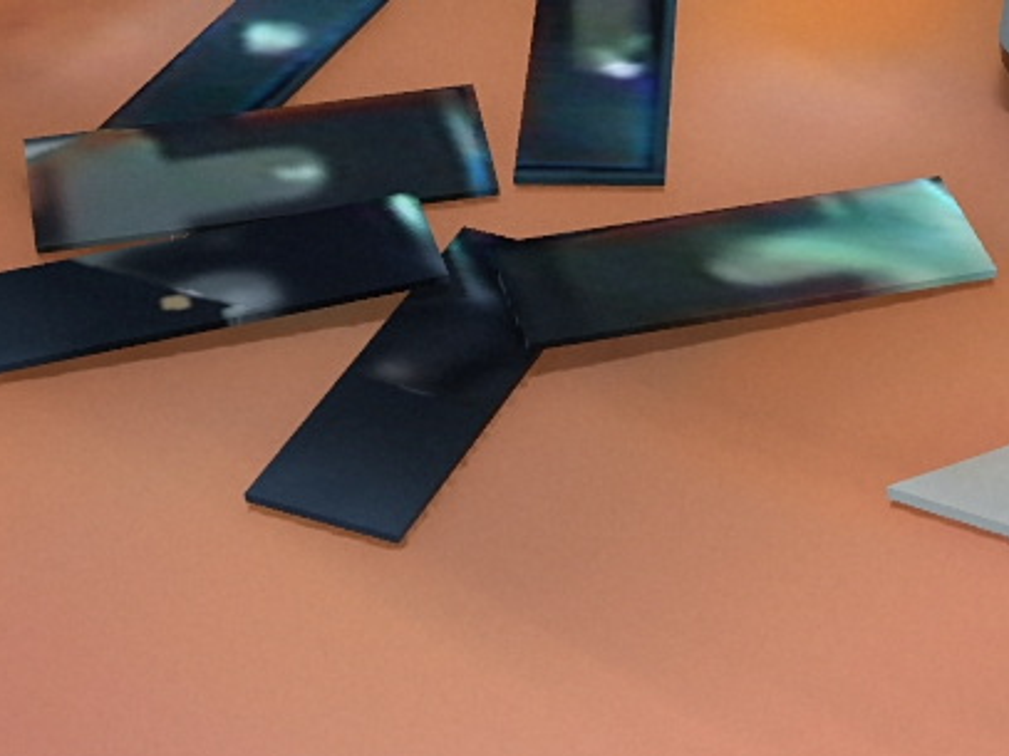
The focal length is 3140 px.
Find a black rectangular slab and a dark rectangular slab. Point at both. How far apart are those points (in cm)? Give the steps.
Black rectangular slab: pixel (608, 266), depth: about 41.4 cm
Dark rectangular slab: pixel (596, 50), depth: about 45.8 cm
Difference in the image plane: about 3.5 cm
Depth difference = 45.8 - 41.4 = 4.4 cm
Straight-line distance = sqrt(difference in the image plane^2 + depth difference^2) = sqrt(3.5^2 + 4.4^2) = 5.6 cm
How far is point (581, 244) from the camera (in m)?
0.417
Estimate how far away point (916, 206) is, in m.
0.426
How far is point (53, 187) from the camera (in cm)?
43.0
